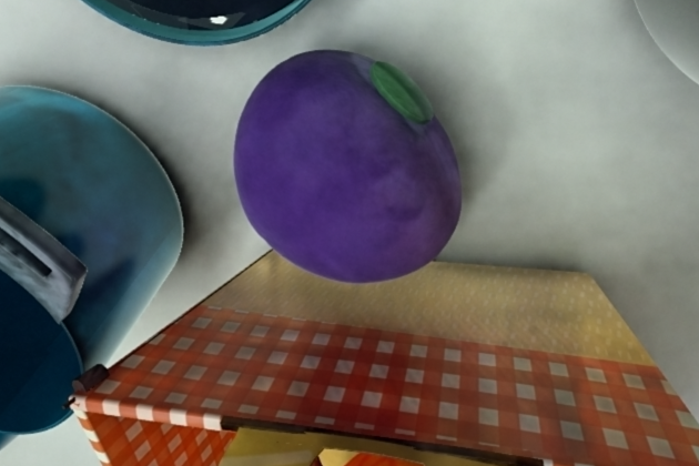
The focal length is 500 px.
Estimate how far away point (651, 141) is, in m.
0.181
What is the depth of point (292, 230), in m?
0.146
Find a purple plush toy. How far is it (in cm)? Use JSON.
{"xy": [371, 162], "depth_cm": 13.7}
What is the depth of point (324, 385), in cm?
14.8
